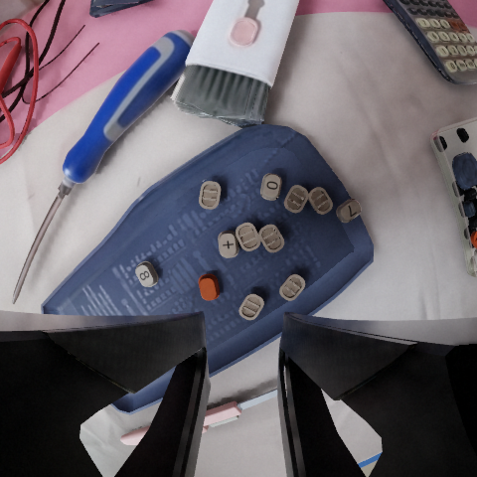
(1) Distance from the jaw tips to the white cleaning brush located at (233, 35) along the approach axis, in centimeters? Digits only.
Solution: 2.6
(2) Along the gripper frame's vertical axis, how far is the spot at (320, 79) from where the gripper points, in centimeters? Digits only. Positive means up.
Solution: 10.2
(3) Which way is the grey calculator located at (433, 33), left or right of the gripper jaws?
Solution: right
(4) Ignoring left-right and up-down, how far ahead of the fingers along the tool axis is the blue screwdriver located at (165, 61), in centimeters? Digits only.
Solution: 3.3
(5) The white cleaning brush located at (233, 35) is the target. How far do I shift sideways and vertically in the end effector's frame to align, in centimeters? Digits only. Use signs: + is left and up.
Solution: [0.5, 10.8]
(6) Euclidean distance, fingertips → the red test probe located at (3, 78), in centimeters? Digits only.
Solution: 22.1
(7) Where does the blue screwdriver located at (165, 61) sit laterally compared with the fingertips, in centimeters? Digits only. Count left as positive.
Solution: 3.5
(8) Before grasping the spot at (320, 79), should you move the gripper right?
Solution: Yep
